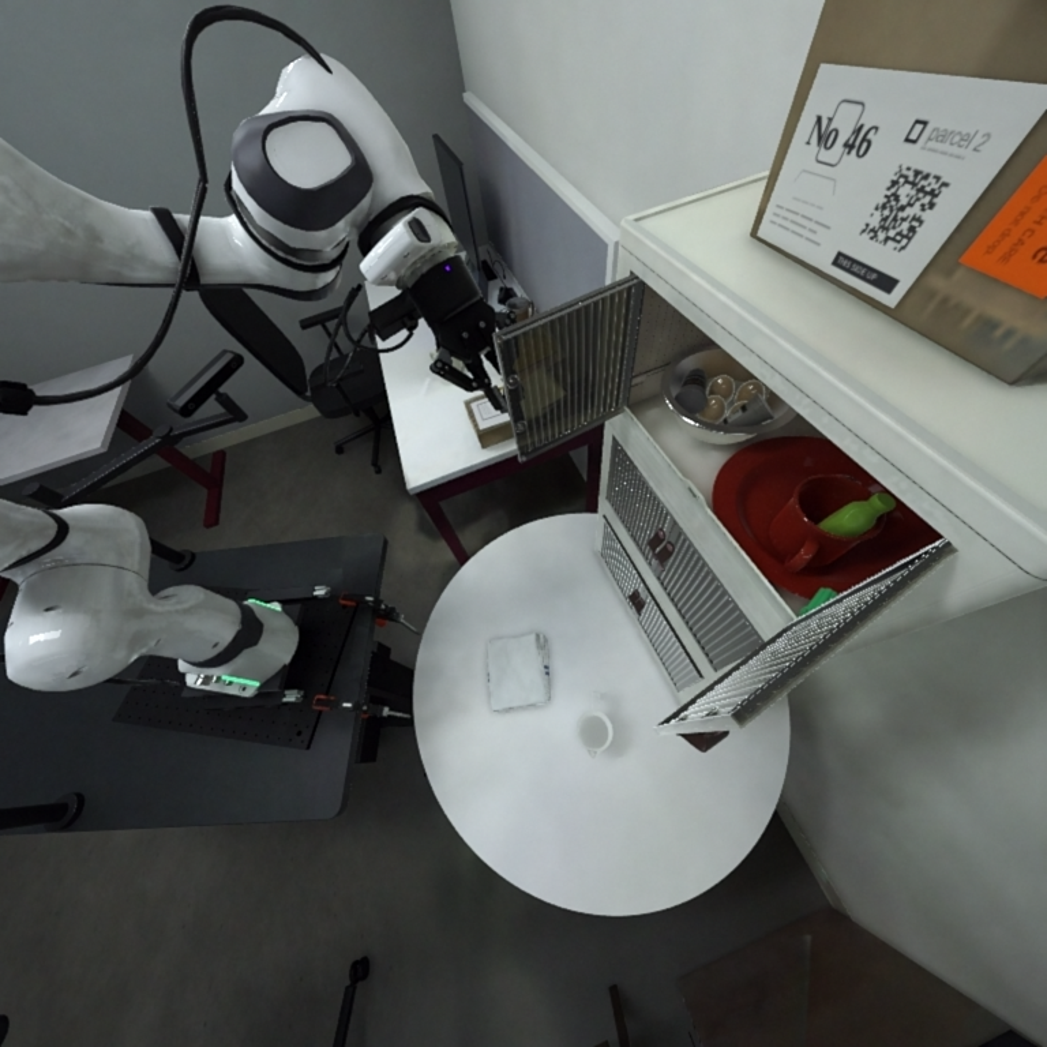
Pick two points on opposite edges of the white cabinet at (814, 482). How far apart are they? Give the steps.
True span ≈ 47.5 cm
Edge pixels: (677, 200), (891, 639)
Span in pixels = √((891 − 677)² + (639 − 200)²) = 488 px
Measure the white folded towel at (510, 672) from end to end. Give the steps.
True span ≈ 15.5 cm
Edge pixels: (488, 674), (549, 669)
Span in pixels = √((549 − 488)² + (674 − 669)²) = 61 px
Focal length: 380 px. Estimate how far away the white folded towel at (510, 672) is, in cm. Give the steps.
Distance from the camera = focal length × true span / span in pixels = 380 × 15.5 / 61 = 96.6 cm
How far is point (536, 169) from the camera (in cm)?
118.3
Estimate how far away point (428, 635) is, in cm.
104.5
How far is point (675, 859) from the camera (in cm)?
75.1
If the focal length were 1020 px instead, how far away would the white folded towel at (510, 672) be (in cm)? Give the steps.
Distance from the camera = focal length × true span / span in pixels = 1020 × 15.5 / 61 = 259.2 cm
